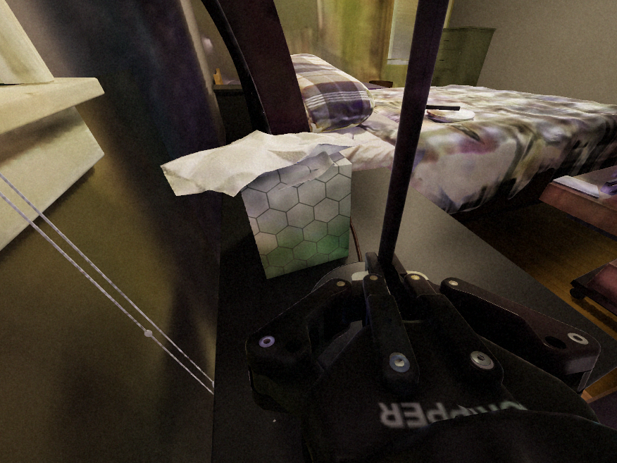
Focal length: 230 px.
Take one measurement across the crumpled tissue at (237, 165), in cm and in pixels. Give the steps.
Physical size ≈ 18.0 cm
Edge pixels: (172, 189), (328, 133)
Size in the image = sqrt((328 - 172)^2 + (189 - 133)^2) = 166 px
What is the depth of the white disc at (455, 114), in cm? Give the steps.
Physical size ≈ 19.9 cm
Edge pixels: (428, 114), (474, 114)
Size in the image = 474 - 428 = 46 px
Depth = focal length * physical size / size in the image = 230 * 19.9 / 46 = 99.5 cm
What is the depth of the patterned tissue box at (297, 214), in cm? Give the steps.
Physical size ≈ 10.8 cm
Edge pixels: (251, 228), (350, 199)
Size in the image = sqrt((350 - 251)^2 + (228 - 199)^2) = 103 px
Depth = focal length * physical size / size in the image = 230 * 10.8 / 103 = 24.1 cm
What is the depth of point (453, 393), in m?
0.066
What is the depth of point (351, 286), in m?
0.117
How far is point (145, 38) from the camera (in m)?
0.588
